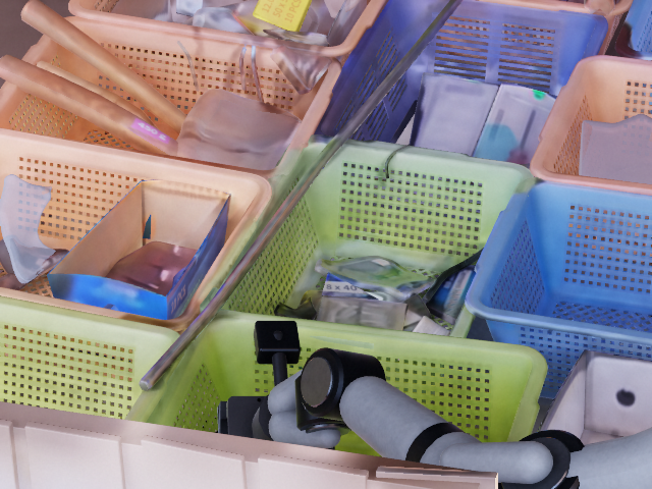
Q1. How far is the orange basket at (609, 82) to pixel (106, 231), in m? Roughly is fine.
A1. I'd say 0.7 m.

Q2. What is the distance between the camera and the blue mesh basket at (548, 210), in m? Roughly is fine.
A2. Maybe 2.8 m.

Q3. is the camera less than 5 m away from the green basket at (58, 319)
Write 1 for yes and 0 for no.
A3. 1

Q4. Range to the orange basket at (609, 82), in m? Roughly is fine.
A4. Its depth is about 3.0 m.

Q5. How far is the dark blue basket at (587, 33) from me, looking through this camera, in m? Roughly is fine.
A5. It's 3.1 m away.

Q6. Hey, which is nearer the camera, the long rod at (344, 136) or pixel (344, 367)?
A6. It's pixel (344, 367).

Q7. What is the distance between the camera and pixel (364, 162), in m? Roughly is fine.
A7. It's about 2.9 m away.

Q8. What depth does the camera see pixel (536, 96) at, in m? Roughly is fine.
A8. About 3.1 m from the camera.

